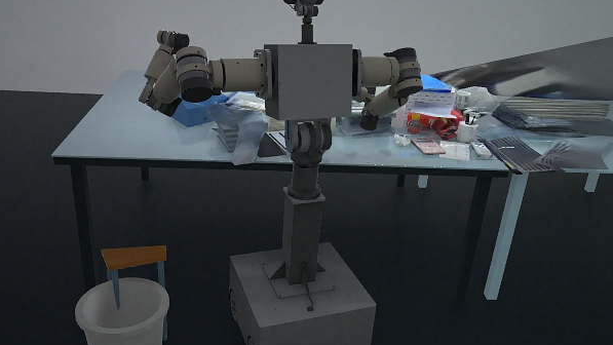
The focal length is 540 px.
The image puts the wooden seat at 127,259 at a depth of 2.2 metres.
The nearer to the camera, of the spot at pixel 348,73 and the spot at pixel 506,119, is the spot at pixel 348,73.
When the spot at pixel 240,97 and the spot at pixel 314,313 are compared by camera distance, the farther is the spot at pixel 240,97.
